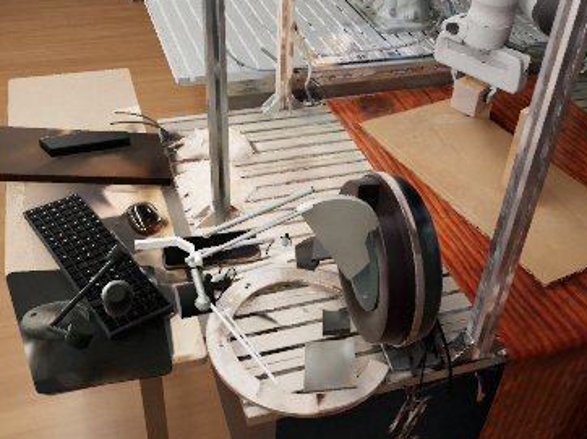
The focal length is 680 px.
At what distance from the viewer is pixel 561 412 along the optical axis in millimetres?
1192

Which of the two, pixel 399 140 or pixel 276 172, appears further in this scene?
pixel 399 140

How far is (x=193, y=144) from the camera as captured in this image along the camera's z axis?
1.406 m

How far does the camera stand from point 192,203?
1.277 m

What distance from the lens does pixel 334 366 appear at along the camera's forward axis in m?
0.925

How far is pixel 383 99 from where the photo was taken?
1.624m

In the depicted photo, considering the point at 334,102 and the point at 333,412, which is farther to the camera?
the point at 334,102

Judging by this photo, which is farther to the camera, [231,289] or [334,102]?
[334,102]

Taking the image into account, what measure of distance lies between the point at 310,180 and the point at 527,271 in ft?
1.488

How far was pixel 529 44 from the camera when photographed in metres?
1.756

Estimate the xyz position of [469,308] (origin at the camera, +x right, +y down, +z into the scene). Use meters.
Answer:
(0.289, 0.146, 1.121)

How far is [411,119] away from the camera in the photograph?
61.11 inches

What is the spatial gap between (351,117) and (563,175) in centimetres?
47.6

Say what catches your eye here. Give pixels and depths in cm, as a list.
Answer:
- black elongated box (62,144): 137.1 cm
- dark brown rectangular panel (132,167): 135.6 cm

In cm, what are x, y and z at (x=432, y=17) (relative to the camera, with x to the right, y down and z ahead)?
(37.3, -54.6, 181.2)

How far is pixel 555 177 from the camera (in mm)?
1397

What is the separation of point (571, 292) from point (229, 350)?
22.95 inches

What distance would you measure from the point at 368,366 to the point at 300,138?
0.632 metres
